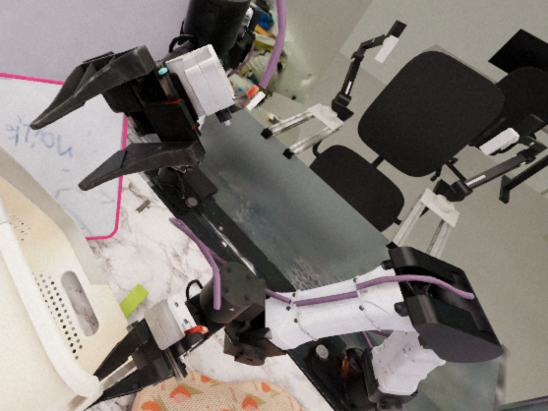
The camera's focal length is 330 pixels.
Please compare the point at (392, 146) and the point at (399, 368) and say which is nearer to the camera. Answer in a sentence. I'd say the point at (399, 368).
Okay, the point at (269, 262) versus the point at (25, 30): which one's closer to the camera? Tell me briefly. the point at (25, 30)
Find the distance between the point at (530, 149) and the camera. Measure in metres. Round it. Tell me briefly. 1.21 m from the camera.
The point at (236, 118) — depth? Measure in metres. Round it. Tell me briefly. Somewhere near 1.13 m.
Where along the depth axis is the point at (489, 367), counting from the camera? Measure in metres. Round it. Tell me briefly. Somewhere near 0.99 m.
